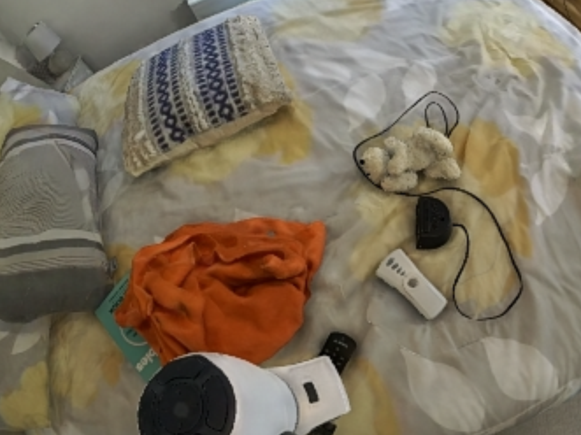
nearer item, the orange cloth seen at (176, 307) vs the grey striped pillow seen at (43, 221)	The orange cloth
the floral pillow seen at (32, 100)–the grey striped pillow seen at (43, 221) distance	59.0 cm
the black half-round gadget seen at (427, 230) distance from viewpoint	55.2 cm
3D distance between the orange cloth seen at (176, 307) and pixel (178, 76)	61.5 cm
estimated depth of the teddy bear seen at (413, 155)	60.9 cm
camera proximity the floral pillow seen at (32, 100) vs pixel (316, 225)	Pixel (316, 225)
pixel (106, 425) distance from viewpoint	52.8 cm
